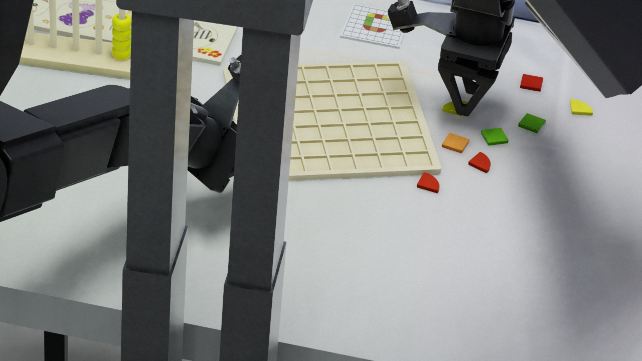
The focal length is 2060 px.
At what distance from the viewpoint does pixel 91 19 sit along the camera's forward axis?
2.52 meters

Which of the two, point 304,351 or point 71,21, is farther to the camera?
point 71,21

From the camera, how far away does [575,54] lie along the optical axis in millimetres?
1985

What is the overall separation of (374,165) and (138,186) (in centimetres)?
55.2

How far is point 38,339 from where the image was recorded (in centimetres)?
315.2

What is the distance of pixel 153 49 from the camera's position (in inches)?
68.23

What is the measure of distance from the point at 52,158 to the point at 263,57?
0.32 meters

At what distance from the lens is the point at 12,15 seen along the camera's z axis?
181.2 cm

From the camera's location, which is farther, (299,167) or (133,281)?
(299,167)

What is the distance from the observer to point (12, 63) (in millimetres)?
1839

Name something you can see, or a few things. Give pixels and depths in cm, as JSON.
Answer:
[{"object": "white pattern card", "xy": [366, 19], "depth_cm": 256.7}]

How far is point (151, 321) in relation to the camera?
1.92m

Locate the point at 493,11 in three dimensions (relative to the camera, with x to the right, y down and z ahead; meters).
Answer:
(0.192, -0.188, 2.295)

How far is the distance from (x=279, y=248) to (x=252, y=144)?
15.6cm

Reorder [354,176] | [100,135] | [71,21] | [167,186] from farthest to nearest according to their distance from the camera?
[71,21]
[354,176]
[100,135]
[167,186]

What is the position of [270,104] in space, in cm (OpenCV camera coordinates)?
(-4.3, -6.5, 174.8)

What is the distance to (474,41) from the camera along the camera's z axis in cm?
233.5

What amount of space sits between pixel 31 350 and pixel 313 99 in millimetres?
906
